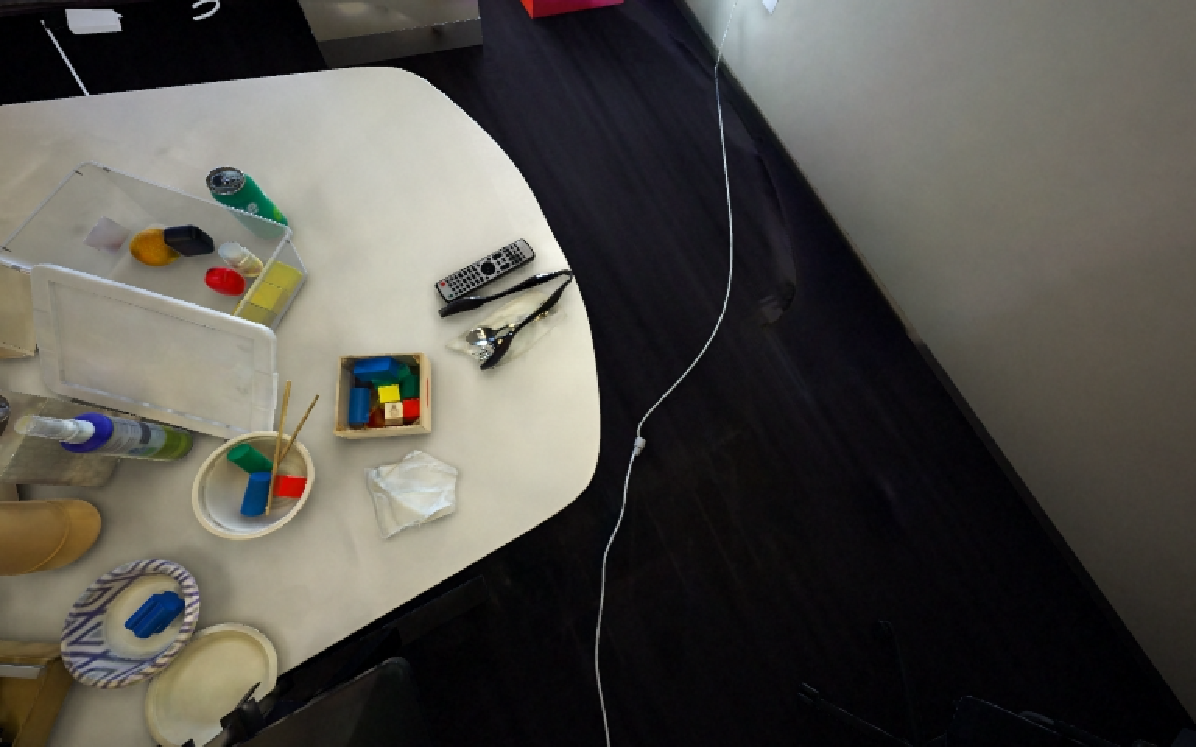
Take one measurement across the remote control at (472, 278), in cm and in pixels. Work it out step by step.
Real span: about 20.6 cm
Opposite edges: (439, 296), (530, 248)
Apparent span = sqrt((530 - 439)^2 + (296 - 248)^2) = 103 px
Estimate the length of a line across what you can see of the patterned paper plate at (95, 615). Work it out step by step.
Real span: about 15.2 cm
Opposite edges: (99, 578), (161, 670)
Apparent span = sqrt((161 - 99)^2 + (670 - 578)^2) = 111 px
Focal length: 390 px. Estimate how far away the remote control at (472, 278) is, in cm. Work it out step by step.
Distance from the camera = focal length * real span / apparent span = 390 * 20.6 / 103 = 78.0 cm
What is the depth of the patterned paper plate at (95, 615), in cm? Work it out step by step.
Distance from the camera = focal length * real span / apparent span = 390 * 15.2 / 111 = 53.4 cm
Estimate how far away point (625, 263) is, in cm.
174.5
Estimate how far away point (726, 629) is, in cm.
138.4
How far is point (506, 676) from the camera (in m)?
1.229
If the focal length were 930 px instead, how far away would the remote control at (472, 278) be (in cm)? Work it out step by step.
Distance from the camera = focal length * real span / apparent span = 930 * 20.6 / 103 = 186.0 cm
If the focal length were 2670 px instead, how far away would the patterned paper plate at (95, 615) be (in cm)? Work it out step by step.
Distance from the camera = focal length * real span / apparent span = 2670 * 15.2 / 111 = 365.6 cm
